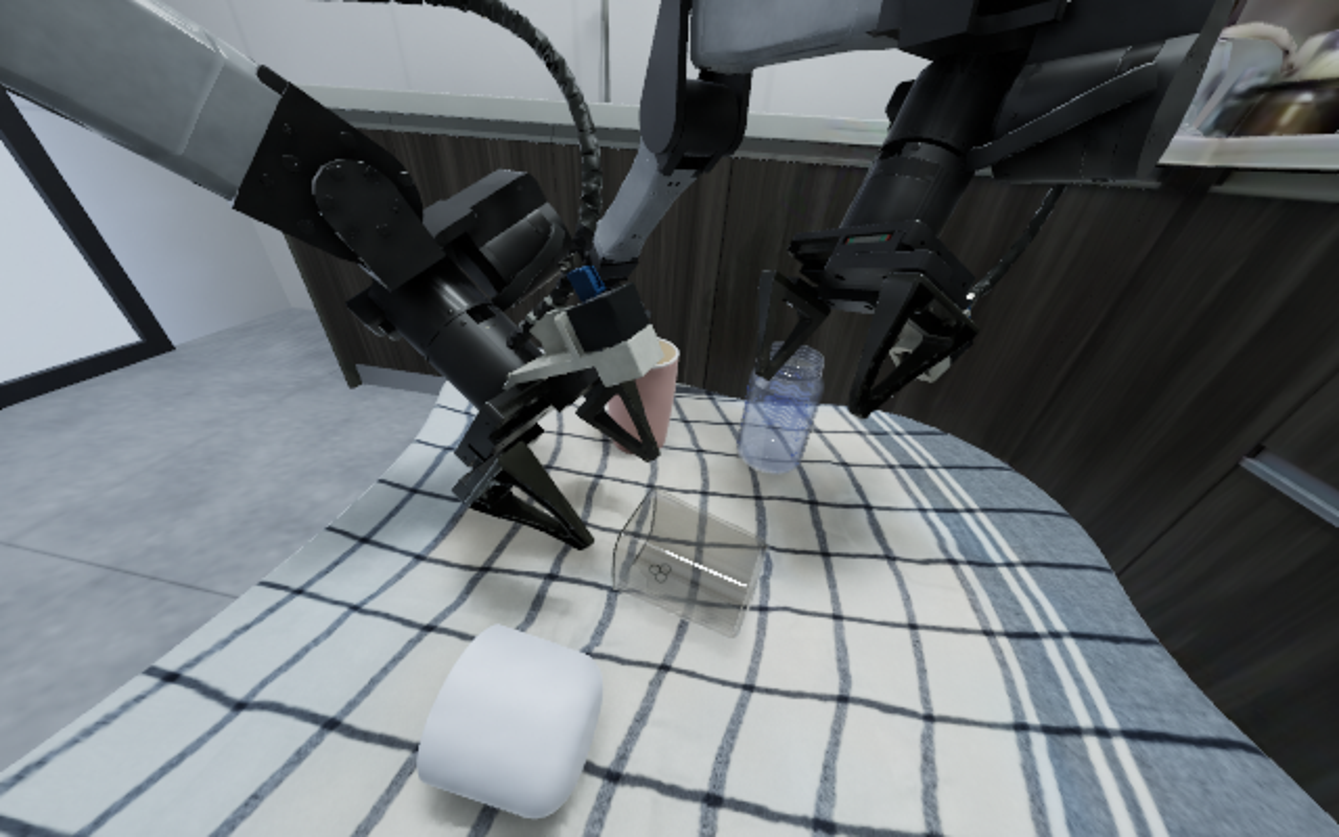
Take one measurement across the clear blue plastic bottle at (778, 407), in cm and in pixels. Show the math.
Physical size ~ 6.7 cm
Opposite edges: (744, 401), (815, 415)
Size in pixels = sqrt((815 - 744)**2 + (415 - 401)**2) = 72 px
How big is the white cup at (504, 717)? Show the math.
Physical size ~ 7.5 cm
Opposite edges: (437, 695), (589, 747)
Size in pixels = sqrt((589 - 437)**2 + (747 - 695)**2) = 161 px
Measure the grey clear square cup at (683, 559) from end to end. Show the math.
Physical size ~ 9.2 cm
Opposite edges: (619, 532), (755, 590)
Size in pixels = sqrt((755 - 619)**2 + (590 - 532)**2) = 148 px
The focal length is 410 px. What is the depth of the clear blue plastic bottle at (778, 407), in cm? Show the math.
Distance = focal length * physical size / size in pixels = 410 * 6.7 / 72 = 38.2 cm
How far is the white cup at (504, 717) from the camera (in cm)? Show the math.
Distance = focal length * physical size / size in pixels = 410 * 7.5 / 161 = 19.1 cm
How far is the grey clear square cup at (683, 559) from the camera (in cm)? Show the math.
Distance = focal length * physical size / size in pixels = 410 * 9.2 / 148 = 25.5 cm
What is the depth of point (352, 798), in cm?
20.1
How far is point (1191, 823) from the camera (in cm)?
21.0
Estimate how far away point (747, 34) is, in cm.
31.1
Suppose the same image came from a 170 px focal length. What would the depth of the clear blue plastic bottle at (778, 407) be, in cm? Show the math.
Distance = focal length * physical size / size in pixels = 170 * 6.7 / 72 = 15.8 cm
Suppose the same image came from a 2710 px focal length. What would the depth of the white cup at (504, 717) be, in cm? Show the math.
Distance = focal length * physical size / size in pixels = 2710 * 7.5 / 161 = 126.2 cm
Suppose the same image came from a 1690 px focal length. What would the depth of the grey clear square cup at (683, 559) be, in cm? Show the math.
Distance = focal length * physical size / size in pixels = 1690 * 9.2 / 148 = 105.1 cm
